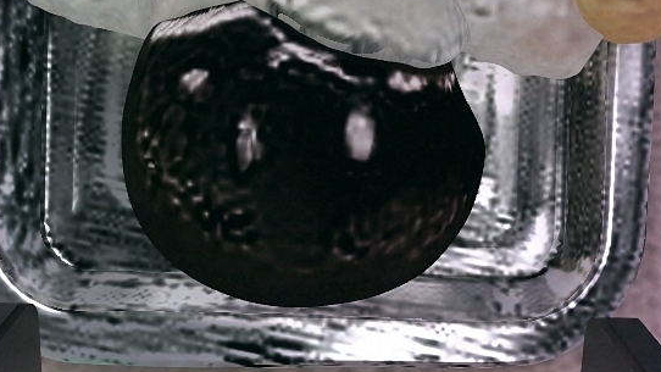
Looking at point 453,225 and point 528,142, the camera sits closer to point 453,225.
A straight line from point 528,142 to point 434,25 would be 7.5 cm long.
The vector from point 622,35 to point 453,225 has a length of 5.7 cm.
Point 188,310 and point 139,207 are 4.6 cm apart.
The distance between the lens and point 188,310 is 25.0 cm.
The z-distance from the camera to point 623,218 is 25.1 cm.
